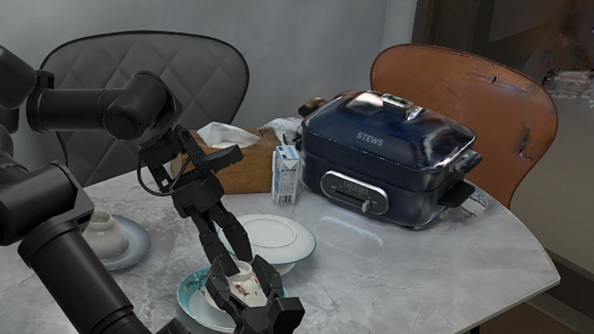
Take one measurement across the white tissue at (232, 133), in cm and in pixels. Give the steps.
Actual size ≈ 10.9 cm
Opposite edges: (198, 134), (251, 133)
Apparent size = √((251 - 198)² + (134 - 133)²) = 53 px
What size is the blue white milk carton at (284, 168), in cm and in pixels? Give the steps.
Actual size ≈ 12.3 cm
Opposite edges: (283, 205), (286, 146)
Apparent size = √((286 - 283)² + (205 - 146)²) = 59 px
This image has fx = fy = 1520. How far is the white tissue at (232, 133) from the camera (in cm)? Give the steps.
Distance = focal length × actual size / apparent size = 1520 × 10.9 / 53 = 312.6 cm
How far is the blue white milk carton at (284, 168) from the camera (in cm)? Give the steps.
Distance = focal length × actual size / apparent size = 1520 × 12.3 / 59 = 316.9 cm
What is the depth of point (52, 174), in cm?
219.8
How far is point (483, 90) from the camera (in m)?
3.51
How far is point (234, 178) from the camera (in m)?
3.13
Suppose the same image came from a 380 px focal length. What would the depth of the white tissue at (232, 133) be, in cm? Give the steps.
Distance = focal length × actual size / apparent size = 380 × 10.9 / 53 = 78.2 cm
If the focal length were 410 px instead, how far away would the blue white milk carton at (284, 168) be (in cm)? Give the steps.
Distance = focal length × actual size / apparent size = 410 × 12.3 / 59 = 85.5 cm
